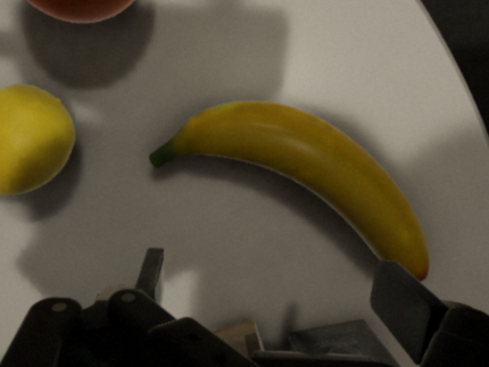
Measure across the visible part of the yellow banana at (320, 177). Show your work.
Physical size ≈ 14.1 cm
Edge pixels: (186, 120), (418, 220)
Size in pixels = √((418 - 186)² + (220 - 120)²) = 253 px
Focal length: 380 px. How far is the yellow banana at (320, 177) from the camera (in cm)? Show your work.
Depth = focal length · physical size / size in pixels = 380 · 14.1 / 253 = 21.2 cm
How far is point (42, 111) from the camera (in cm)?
18.9
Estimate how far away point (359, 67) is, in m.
0.223
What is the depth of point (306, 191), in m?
0.244
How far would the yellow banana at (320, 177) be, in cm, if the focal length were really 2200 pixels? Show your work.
Depth = focal length · physical size / size in pixels = 2200 · 14.1 / 253 = 122.6 cm
